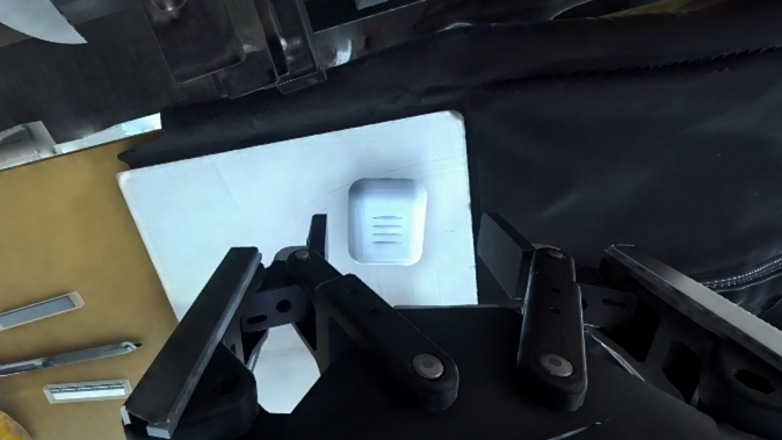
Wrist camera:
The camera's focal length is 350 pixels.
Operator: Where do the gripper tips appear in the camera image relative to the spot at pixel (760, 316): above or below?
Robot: above
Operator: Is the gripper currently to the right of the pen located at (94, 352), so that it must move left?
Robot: yes
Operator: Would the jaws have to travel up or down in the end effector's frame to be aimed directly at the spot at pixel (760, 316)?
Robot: down
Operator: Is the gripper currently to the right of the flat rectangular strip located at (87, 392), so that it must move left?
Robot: yes
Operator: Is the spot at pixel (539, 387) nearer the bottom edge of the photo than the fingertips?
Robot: yes
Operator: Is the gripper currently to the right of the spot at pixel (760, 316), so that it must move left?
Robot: no
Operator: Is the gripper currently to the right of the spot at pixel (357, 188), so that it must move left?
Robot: yes
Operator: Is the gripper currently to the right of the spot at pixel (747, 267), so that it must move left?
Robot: no
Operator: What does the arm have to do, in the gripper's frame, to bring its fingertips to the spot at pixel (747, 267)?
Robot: 22.7 cm to the right; 4.7 cm down; 3.5 cm forward
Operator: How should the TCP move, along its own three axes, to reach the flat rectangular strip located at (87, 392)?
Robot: 23.0 cm to the left; 17.0 cm down; 5.0 cm forward
